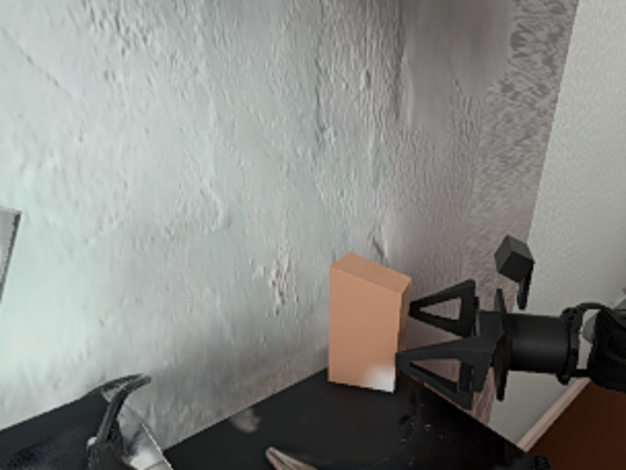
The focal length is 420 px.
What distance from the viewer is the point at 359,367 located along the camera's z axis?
0.39 m

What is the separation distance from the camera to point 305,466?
305 mm

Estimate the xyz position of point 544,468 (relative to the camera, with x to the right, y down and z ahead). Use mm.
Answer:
(181, 182, 273)

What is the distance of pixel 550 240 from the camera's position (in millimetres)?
812

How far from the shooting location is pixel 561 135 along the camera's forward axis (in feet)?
2.31

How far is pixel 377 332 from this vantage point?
1.227ft

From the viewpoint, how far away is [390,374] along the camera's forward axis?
0.38 m

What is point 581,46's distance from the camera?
0.66 meters

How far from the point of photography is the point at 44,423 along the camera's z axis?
0.27 metres

